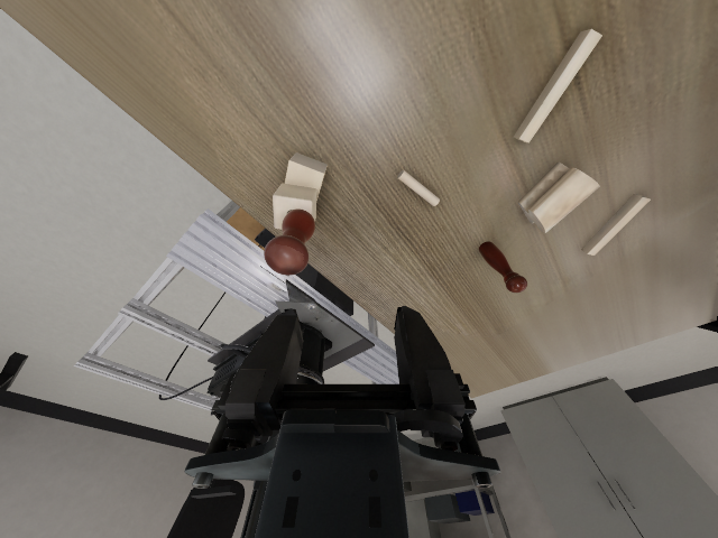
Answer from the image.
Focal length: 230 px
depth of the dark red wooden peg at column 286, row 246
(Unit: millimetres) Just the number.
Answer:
139
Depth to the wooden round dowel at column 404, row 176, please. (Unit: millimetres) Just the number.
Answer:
216
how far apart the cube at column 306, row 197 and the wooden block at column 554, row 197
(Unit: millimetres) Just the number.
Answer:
219
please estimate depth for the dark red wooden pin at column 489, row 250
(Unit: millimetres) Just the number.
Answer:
257
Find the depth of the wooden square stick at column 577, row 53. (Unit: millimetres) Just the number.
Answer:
165
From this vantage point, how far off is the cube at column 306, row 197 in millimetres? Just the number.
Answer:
180
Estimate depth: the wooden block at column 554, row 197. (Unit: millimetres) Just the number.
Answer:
211
